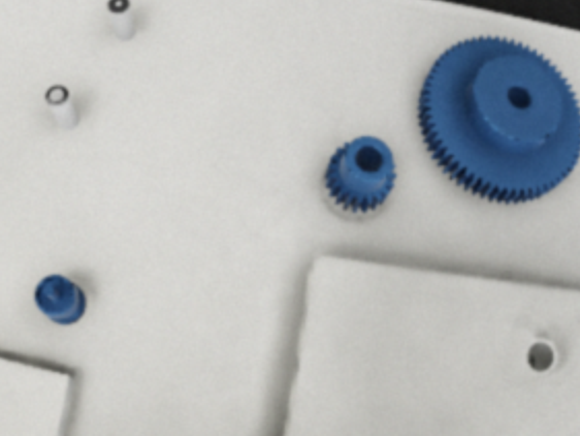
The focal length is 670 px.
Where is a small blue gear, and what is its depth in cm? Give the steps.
Pixel: (358, 176)
Edges: (360, 136), (360, 208)
Apparent size = 208 − 136 = 72 px
Real size ≈ 2.3 cm
Distance = focal length × real size ÷ apparent size = 670 × 2.3 ÷ 72 = 21.4 cm
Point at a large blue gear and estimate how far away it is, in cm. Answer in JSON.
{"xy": [492, 149], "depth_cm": 21.3}
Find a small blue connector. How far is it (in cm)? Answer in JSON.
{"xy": [65, 306], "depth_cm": 19.0}
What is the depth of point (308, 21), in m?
0.244
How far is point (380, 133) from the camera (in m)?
0.226
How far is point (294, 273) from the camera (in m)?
0.207
